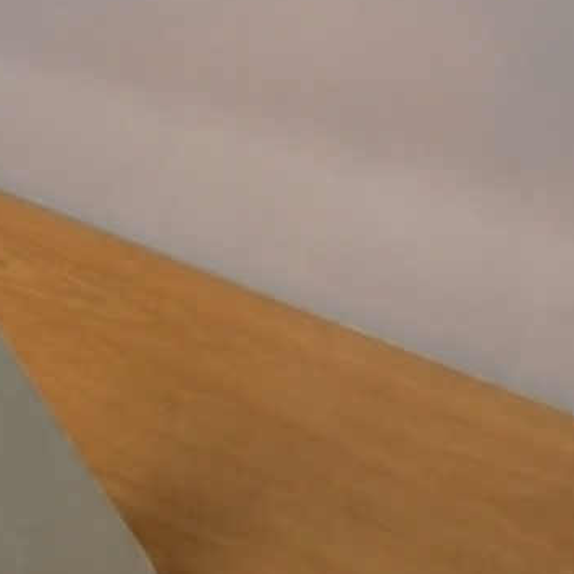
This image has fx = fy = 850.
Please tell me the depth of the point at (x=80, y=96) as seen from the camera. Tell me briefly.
0.556 m, roughly.

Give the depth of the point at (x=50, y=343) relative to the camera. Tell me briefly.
0.491 m from the camera.

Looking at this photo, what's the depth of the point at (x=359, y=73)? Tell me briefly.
Looks like 0.429 m.

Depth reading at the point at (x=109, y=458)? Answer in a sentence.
I'd say 0.417 m.

